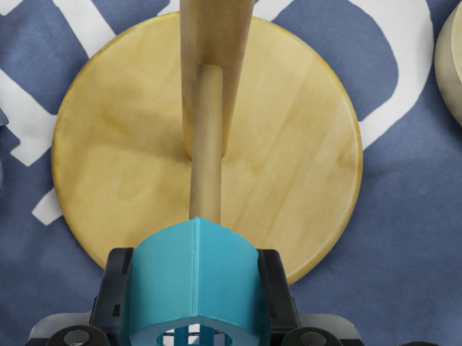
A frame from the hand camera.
### How far do the arm's fingertips sit from the spot at pixel (352, 252) in metres?
roughly 0.180 m

### Does the ray from the fingers go within 0.03 m of the spot at pixel (142, 217)? Write 1 for yes and 0 for no.
0

### Must the jaws be moved left so they line up with the spot at pixel (302, 69)? Write 1 for yes and 0 for no.
0

